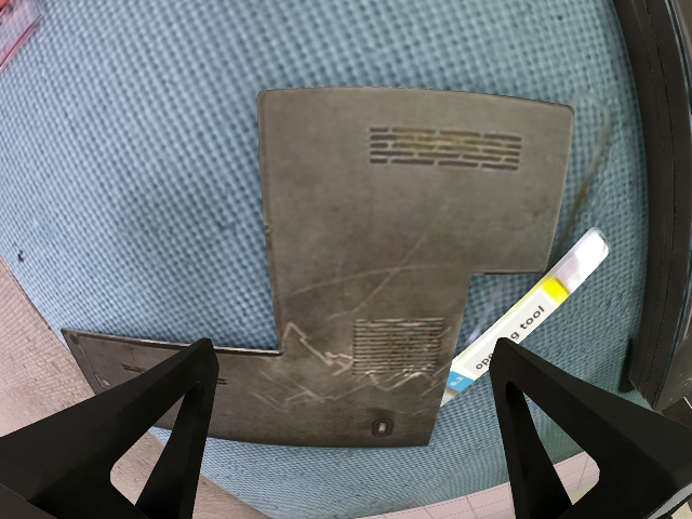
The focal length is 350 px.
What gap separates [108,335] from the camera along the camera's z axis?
0.15 metres

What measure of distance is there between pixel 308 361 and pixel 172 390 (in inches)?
2.84

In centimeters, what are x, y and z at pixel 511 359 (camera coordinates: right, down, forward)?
(4.9, 3.0, 9.2)

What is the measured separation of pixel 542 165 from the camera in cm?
10.3

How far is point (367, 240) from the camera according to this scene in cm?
11.7

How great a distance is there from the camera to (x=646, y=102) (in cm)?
8.6

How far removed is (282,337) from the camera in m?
0.14

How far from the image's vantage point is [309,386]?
151 mm

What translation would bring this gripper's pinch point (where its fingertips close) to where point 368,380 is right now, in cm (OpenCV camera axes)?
(0.7, 2.2, 4.0)

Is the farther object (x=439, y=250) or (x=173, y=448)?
(x=439, y=250)

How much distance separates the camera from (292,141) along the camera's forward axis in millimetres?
103

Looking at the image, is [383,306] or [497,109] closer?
[497,109]

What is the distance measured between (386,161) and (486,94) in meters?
0.04

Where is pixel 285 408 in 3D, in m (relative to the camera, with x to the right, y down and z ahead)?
(-0.030, 0.074, 0.160)

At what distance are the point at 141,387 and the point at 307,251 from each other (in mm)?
70

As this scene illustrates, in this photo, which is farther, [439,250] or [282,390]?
[282,390]

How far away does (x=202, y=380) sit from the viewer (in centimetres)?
9.6

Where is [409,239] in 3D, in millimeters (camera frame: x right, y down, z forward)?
(21, -7, 116)

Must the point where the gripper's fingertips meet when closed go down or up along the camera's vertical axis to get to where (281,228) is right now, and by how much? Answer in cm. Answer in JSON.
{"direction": "up", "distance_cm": 4.2}

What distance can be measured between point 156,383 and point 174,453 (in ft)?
0.10

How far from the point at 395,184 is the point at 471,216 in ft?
0.10

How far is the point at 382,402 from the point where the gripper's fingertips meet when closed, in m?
0.06

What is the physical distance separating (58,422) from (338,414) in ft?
0.44

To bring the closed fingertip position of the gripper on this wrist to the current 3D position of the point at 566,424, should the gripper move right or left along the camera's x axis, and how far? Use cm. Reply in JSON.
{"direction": "right", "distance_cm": 4.8}

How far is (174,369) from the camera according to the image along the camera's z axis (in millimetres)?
80

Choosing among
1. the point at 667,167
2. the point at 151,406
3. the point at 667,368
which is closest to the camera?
the point at 151,406

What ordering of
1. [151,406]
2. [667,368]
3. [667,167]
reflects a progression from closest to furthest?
[151,406] < [667,167] < [667,368]
